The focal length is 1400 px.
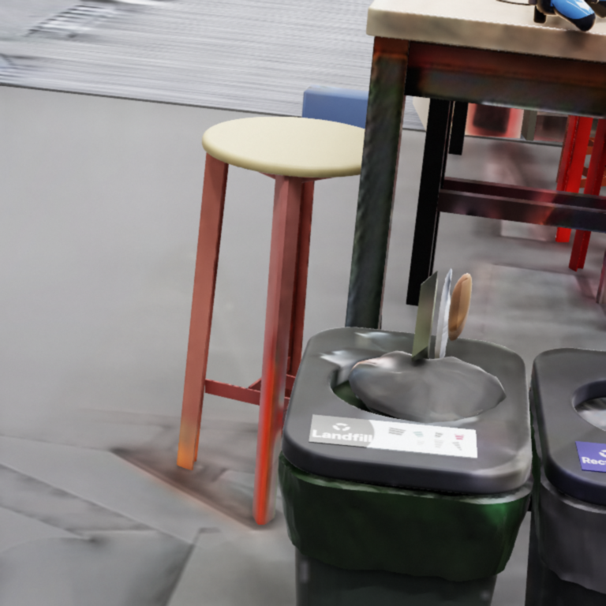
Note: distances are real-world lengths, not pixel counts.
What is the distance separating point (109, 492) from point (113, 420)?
29.7cm

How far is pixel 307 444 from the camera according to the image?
65.12 inches

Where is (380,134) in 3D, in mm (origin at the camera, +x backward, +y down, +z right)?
(-1925, -232, 107)

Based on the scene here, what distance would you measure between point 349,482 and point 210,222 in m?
0.94

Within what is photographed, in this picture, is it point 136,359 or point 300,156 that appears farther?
point 136,359

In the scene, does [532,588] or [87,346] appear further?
[87,346]

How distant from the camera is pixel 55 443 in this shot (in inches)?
107.06

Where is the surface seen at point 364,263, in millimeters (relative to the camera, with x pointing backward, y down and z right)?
(-1995, -56, 87)

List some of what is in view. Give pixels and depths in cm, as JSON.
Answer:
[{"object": "stool", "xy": [298, 141], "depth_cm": 241.5}]

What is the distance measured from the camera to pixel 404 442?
167.5cm

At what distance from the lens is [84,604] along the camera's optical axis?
222.2cm

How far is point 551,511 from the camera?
1.67 m

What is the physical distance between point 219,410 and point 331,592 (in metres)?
1.22

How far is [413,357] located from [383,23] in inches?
17.53

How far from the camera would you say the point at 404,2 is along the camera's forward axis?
1.91m

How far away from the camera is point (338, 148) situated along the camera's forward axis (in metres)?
2.39

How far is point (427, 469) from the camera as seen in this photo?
1623 millimetres

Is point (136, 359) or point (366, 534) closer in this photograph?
point (366, 534)
